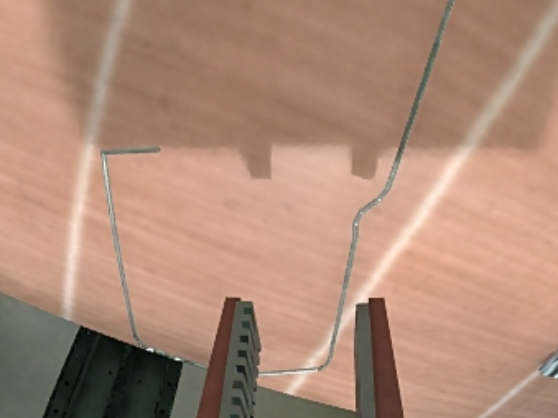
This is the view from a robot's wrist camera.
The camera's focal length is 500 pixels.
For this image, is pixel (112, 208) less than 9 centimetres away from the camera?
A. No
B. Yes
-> A.
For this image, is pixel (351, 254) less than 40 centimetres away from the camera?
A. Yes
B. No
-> A.
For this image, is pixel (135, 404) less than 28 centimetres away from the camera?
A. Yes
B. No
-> B.
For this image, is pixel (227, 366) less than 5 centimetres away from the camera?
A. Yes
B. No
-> B.
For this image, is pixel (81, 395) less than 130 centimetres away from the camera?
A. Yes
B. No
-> A.
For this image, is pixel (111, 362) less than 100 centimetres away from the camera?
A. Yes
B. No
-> A.
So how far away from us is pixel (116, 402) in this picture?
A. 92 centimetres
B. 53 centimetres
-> B.
